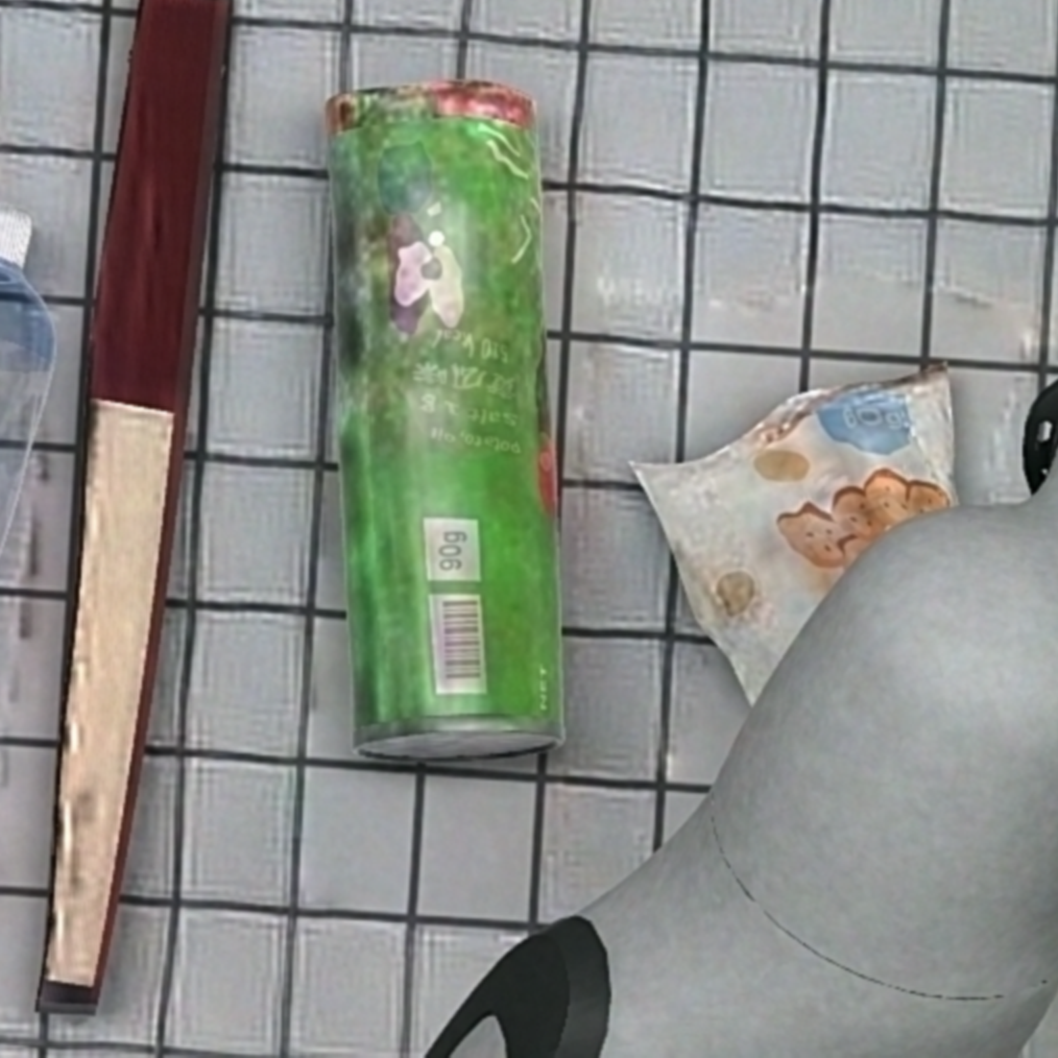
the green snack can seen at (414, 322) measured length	20 centimeters.
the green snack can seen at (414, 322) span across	7 centimeters.
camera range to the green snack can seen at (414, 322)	338 centimeters.
